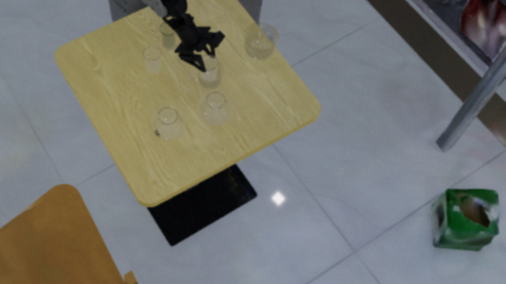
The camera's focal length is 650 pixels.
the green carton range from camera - 2.4 meters
